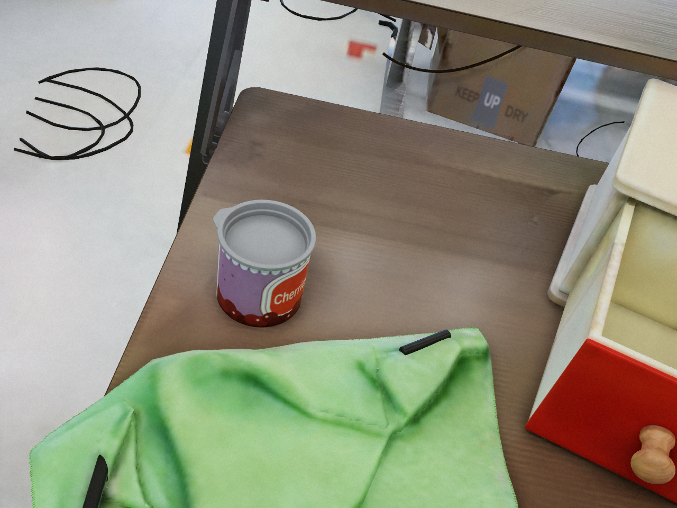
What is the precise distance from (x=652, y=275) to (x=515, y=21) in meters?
0.20

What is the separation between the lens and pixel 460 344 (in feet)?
1.32

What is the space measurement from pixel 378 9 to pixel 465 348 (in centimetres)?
25.8

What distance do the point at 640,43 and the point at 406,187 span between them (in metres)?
0.20

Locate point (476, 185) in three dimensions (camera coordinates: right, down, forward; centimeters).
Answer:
(11.5, -5.7, 56.1)

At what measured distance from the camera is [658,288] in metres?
0.44

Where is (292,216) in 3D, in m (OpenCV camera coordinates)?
(-0.028, -0.023, 0.420)

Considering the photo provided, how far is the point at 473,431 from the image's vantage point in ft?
1.27

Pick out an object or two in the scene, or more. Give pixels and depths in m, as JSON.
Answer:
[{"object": "can", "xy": [248, 262], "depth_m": 0.380}]

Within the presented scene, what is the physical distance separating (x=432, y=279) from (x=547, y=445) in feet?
0.45

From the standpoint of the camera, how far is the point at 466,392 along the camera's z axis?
405 millimetres

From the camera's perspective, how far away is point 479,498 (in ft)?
1.16

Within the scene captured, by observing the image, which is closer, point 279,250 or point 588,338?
point 588,338

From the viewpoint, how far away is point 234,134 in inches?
21.87

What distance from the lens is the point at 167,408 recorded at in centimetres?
34.3

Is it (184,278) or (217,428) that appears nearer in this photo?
(217,428)

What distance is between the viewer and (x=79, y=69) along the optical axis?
1.77 metres
